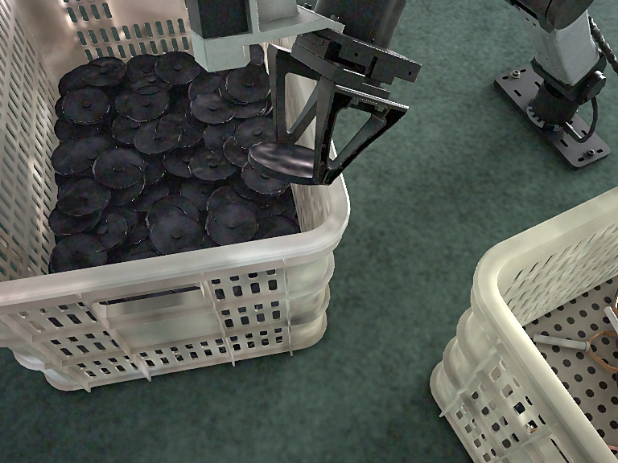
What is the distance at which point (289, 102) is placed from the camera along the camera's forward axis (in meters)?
0.662

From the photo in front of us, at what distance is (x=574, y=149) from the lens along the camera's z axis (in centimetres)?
84.9

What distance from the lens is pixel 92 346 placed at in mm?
582

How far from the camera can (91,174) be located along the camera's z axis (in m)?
0.786

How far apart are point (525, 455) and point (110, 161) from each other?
0.605 metres

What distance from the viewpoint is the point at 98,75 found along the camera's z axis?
0.876m

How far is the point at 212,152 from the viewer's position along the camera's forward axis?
811 millimetres

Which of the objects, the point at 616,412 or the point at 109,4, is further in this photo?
the point at 109,4

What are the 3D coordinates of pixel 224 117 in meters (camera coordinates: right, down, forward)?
(-0.122, -0.163, 0.839)

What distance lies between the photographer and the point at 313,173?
1.343ft

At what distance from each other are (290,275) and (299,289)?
0.035 metres

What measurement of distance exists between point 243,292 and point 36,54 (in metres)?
0.522

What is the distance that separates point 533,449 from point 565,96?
503mm

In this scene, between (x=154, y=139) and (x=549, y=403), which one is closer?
(x=549, y=403)

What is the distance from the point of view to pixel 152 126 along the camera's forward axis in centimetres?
82.6

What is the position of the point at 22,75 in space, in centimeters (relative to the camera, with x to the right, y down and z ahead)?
(-36.6, -19.9, 74.9)

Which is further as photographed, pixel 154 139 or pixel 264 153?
pixel 154 139
